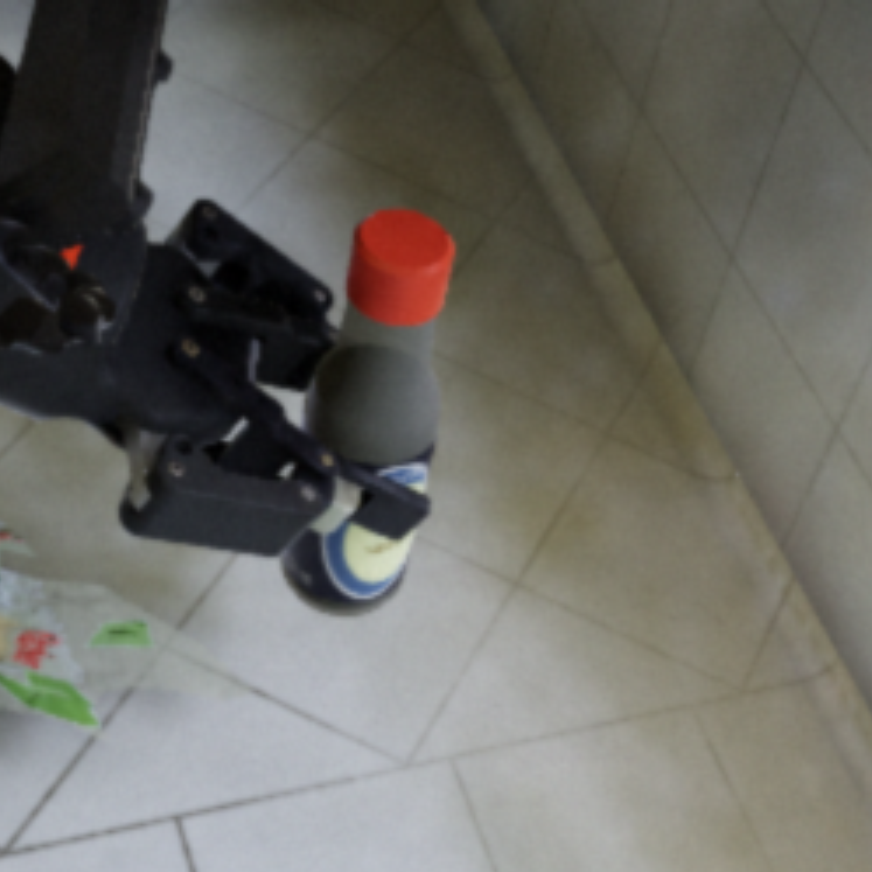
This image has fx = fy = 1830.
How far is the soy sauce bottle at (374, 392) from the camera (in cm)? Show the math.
Real size ~ 4.4 cm
Opposite edges: (312, 377), (440, 409)
Size in pixels = sqrt((440 - 312)**2 + (409 - 377)**2) = 132 px
Depth = focal length * real size / size in pixels = 1830 * 4.4 / 132 = 61.0 cm
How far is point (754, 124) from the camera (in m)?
0.802
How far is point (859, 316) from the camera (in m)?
0.750
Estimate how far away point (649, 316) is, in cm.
92.0
